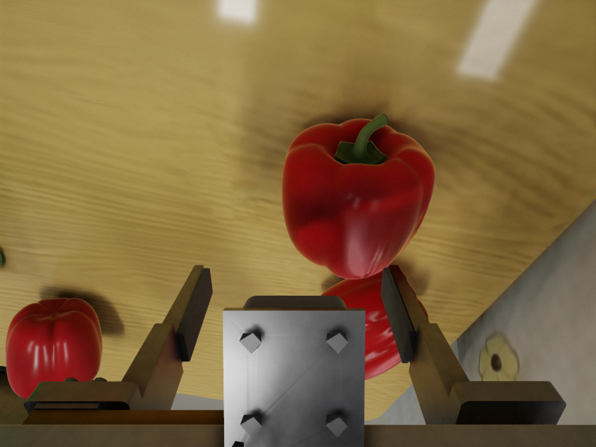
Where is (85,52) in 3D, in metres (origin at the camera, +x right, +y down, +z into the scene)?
(-0.116, -0.094, 0.199)

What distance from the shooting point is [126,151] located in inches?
9.43

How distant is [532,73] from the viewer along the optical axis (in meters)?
0.195

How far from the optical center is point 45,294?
34.8 centimetres

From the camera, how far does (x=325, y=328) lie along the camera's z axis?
6.9cm

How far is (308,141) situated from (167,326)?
0.110 meters

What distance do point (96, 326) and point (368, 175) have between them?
0.305 meters

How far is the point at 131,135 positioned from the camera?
23.1 centimetres

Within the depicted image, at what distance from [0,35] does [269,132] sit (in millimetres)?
151

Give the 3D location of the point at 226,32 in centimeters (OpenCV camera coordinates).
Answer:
(-3.7, -9.9, 18.9)

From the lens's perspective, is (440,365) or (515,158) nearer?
(440,365)

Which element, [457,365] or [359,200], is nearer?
[457,365]

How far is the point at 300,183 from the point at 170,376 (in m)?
0.098

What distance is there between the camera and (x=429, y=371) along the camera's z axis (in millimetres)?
116

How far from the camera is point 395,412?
50.7cm

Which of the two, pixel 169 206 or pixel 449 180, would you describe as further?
pixel 169 206

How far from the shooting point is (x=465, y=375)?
4.25 inches
